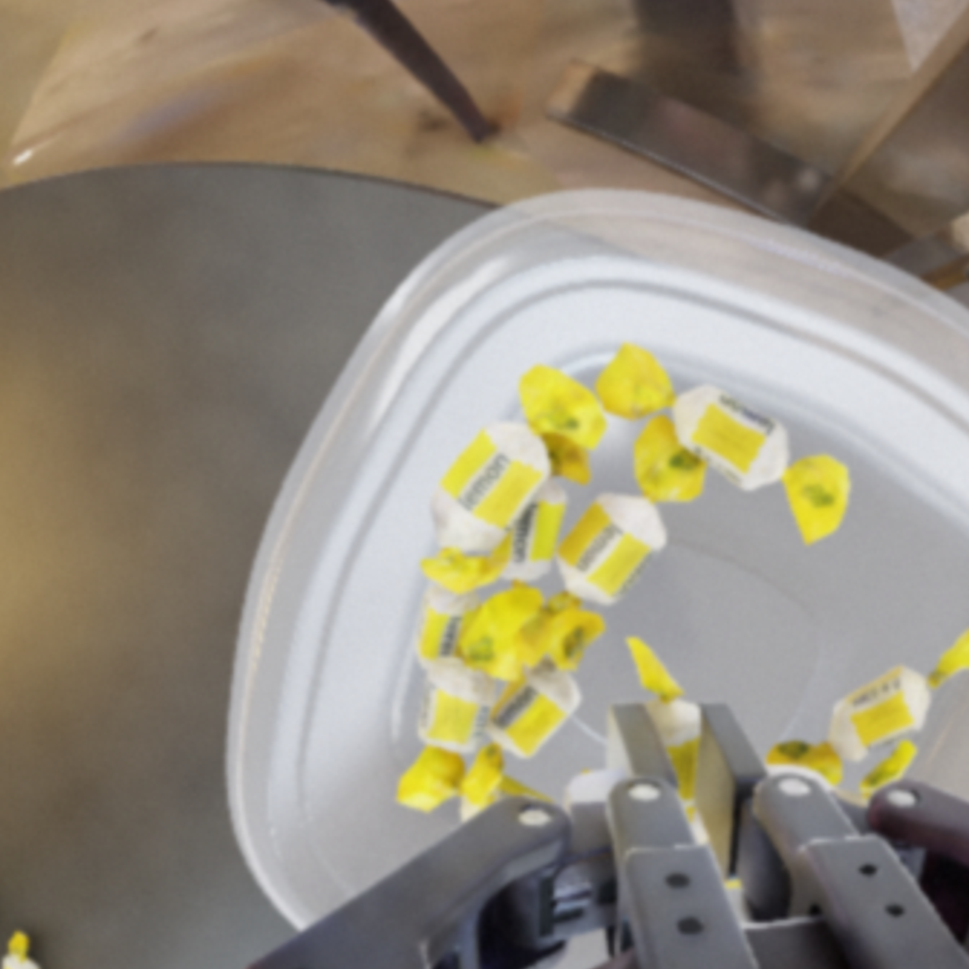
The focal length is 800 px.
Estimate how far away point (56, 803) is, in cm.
24.1
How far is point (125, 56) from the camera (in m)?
0.870
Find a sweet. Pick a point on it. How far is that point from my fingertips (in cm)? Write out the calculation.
Where the fingertips would meet: pixel (667, 743), depth ≈ 16.9 cm
Sweet: pixel (612, 537), depth ≈ 16.4 cm
Ahead = object depth − fingertip depth = 16.4 − 16.9 = -0.5 cm
Right of the fingertips ≈ -1.2 cm
Down from the fingertips ≈ -4.4 cm
Distance = √(ahead² + right² + down²) = √((-0.5)² + (-1.2)² + (-4.4)²) = 4.6 cm
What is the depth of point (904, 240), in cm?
58.2
